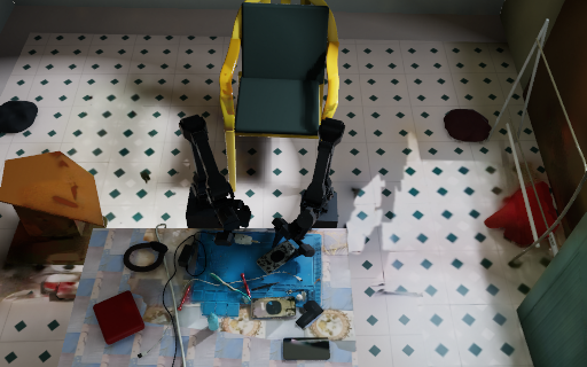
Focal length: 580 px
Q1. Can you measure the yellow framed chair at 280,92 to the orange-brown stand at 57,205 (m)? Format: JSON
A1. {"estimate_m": 1.22}

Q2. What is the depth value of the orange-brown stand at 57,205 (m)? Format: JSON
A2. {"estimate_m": 2.67}

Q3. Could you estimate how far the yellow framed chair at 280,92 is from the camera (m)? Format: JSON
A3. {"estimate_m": 3.00}

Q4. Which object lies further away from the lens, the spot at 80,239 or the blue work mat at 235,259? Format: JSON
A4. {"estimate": "spot at 80,239"}

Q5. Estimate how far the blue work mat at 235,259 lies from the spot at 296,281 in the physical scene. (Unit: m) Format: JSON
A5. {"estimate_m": 0.23}

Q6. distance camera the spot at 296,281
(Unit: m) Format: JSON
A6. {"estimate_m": 2.01}

